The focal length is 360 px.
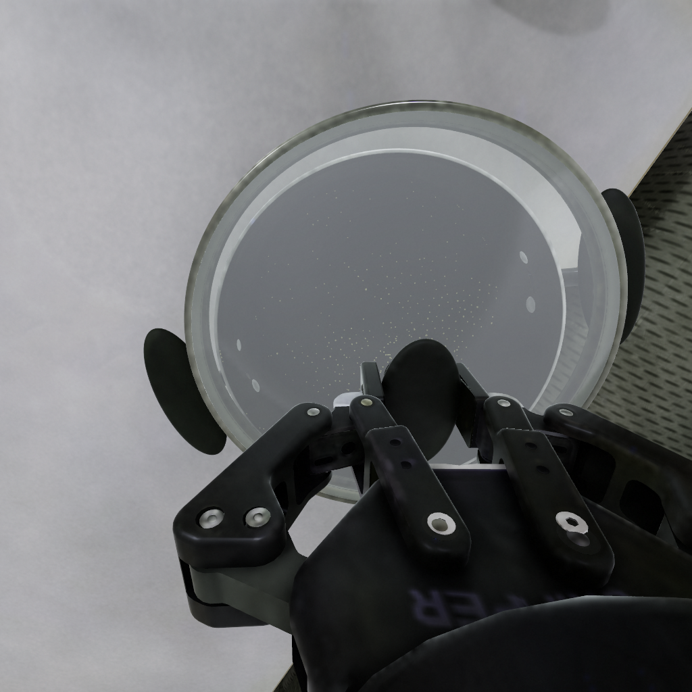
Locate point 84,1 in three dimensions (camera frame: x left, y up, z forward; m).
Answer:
(0.189, 0.248, 0.257)

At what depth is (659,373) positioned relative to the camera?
1.220 feet

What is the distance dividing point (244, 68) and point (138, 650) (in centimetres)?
70.5

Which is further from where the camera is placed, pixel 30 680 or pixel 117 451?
pixel 30 680

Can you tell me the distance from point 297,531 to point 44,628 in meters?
0.382

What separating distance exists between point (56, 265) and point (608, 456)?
41.3cm

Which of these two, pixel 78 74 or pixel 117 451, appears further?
pixel 117 451

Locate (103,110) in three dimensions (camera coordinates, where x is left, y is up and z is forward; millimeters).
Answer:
(190, 185, 279)

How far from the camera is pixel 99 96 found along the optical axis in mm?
276

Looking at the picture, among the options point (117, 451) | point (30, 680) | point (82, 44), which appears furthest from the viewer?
point (30, 680)

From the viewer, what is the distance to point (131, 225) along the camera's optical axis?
12.13 inches

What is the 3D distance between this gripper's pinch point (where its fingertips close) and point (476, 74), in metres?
0.259

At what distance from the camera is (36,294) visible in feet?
1.072

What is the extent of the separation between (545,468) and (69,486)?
49.3cm

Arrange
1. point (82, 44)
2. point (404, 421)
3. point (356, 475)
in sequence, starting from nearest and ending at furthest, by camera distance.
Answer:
point (356, 475)
point (404, 421)
point (82, 44)

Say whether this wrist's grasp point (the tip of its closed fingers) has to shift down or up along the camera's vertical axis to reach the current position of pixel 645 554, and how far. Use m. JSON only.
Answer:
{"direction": "down", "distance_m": 0.025}

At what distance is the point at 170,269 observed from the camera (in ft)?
1.054

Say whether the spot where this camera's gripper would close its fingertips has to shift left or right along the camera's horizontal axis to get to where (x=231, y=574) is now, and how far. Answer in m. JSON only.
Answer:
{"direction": "left", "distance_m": 0.054}

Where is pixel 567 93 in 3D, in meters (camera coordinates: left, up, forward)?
(-0.174, 0.199, 0.281)

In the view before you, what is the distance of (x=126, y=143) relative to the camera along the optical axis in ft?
0.942

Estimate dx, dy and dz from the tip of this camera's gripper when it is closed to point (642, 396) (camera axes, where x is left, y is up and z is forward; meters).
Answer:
(-0.286, -0.037, 0.211)

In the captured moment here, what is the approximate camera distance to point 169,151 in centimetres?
28.9

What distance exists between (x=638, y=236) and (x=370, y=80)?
21.9 centimetres

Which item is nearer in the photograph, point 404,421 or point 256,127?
point 404,421

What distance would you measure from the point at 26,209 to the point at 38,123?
6.9cm

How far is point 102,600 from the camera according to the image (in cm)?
46.1

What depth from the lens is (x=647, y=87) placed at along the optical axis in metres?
0.280
